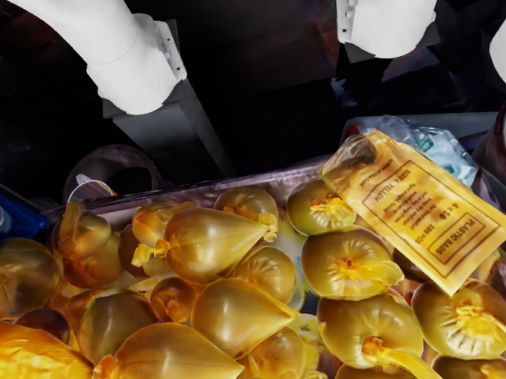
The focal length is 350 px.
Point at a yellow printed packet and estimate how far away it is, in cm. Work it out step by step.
Position in the image: (371, 177)
Edges: (346, 139), (484, 259)
Apparent size = √((484 − 346)² + (259 − 139)²) = 183 px
Actual size ≈ 26.1 cm
Depth = focal length × actual size / apparent size = 350 × 26.1 / 183 = 49.9 cm
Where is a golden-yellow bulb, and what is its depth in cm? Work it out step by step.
Position in the image: (188, 244)
Edges: (201, 285), (207, 208)
Apparent size = √((207 − 201)² + (285 − 208)²) = 77 px
Actual size ≈ 11.8 cm
Depth = focal length × actual size / apparent size = 350 × 11.8 / 77 = 53.6 cm
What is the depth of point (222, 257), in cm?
51.4
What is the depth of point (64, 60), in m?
1.310
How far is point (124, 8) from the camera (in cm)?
53.5
